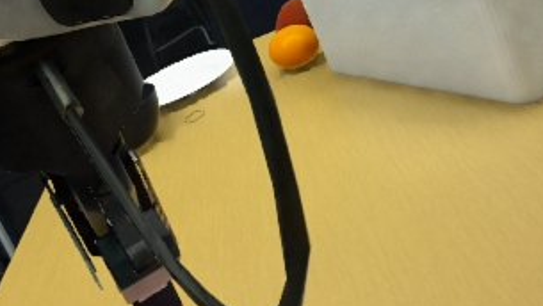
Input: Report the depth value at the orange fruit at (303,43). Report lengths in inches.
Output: 43.5 inches.
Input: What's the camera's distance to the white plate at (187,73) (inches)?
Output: 52.9 inches.
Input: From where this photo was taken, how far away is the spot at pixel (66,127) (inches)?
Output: 10.3 inches.
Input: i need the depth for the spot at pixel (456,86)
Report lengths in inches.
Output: 33.2 inches.
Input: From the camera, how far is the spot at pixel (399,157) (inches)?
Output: 30.5 inches.
